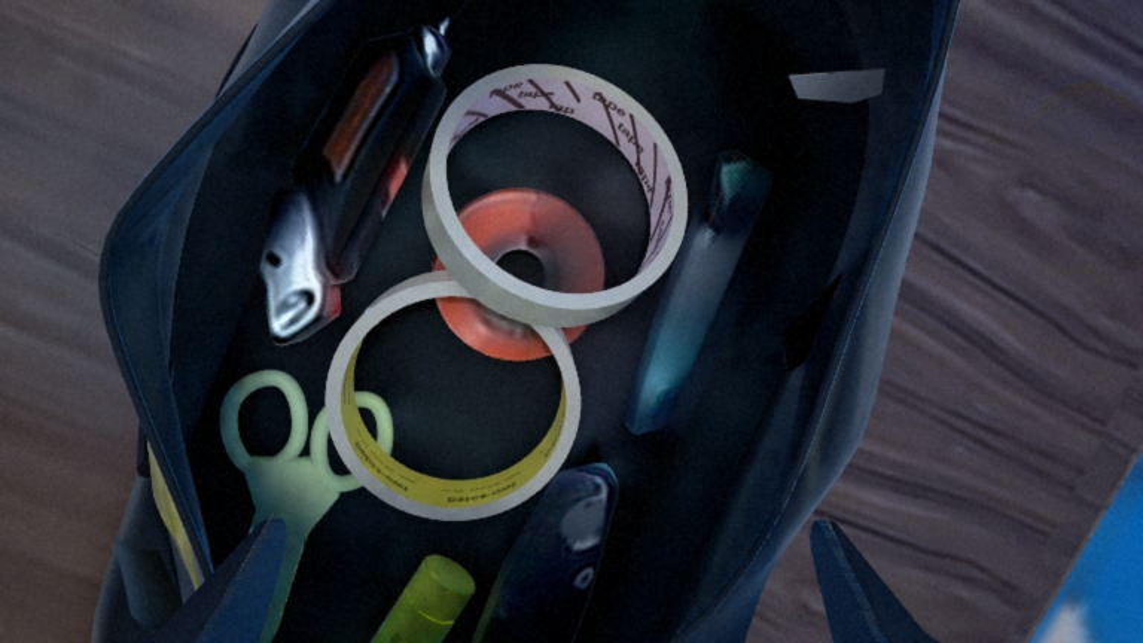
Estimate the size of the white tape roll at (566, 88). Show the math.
Actual size ≈ 9.5 cm
Edge pixels: (454, 99), (644, 290)
Size in pixels = √((644 − 454)² + (290 − 99)²) = 269 px
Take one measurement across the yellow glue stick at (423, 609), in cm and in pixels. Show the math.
Actual size ≈ 2.4 cm
Edge pixels: (401, 595), (450, 626)
Size in pixels = √((450 − 401)² + (626 − 595)²) = 58 px
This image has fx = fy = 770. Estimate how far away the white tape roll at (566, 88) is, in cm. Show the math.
Depth = focal length × actual size / size in pixels = 770 × 9.5 / 269 = 27.2 cm
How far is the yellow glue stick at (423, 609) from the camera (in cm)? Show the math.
Depth = focal length × actual size / size in pixels = 770 × 2.4 / 58 = 31.9 cm
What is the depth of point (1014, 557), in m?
0.373
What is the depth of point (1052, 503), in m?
0.372
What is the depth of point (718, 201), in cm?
30.8
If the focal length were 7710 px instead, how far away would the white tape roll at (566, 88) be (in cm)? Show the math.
Depth = focal length × actual size / size in pixels = 7710 × 9.5 / 269 = 272.3 cm
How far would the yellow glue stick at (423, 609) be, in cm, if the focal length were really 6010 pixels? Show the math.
Depth = focal length × actual size / size in pixels = 6010 × 2.4 / 58 = 248.7 cm
